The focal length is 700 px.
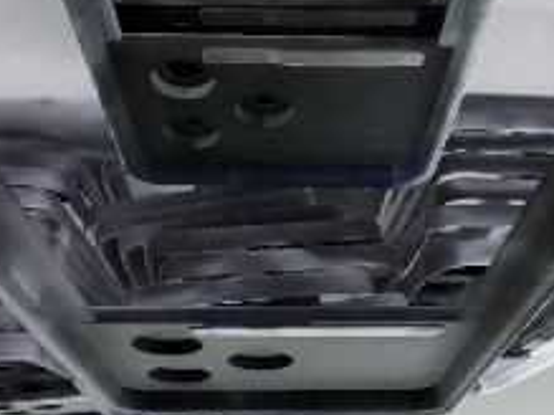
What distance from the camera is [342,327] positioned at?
136mm

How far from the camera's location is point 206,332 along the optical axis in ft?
0.454

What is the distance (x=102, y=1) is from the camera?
139mm

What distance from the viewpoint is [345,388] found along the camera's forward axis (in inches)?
7.03

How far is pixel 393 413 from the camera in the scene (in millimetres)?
179

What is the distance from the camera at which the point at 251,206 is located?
0.848ft

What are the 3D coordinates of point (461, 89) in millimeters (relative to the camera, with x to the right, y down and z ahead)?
(41, -27, 153)

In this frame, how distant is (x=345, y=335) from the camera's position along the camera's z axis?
14.0cm

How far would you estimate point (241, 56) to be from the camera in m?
0.152

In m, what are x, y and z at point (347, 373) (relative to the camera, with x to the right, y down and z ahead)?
(0.016, 0.038, 0.166)

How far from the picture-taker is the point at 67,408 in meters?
0.354

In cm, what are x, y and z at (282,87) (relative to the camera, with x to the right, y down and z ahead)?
(0.1, -2.9, 16.3)
